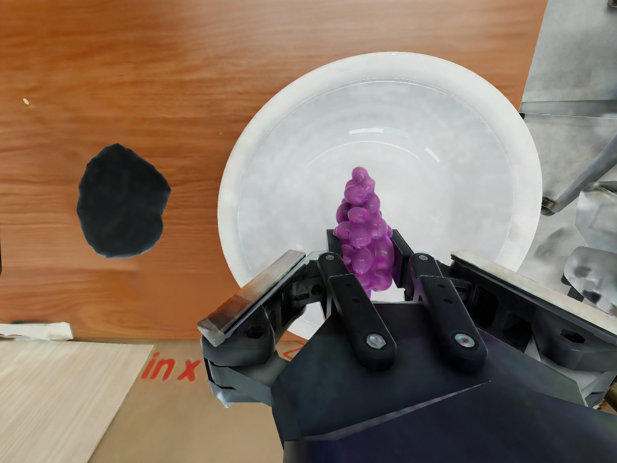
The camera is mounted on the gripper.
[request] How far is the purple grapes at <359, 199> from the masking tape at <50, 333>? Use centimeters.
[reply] 41.4 cm
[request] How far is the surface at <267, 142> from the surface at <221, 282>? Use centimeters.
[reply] 17.8 cm
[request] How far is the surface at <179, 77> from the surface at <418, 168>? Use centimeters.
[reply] 20.6 cm
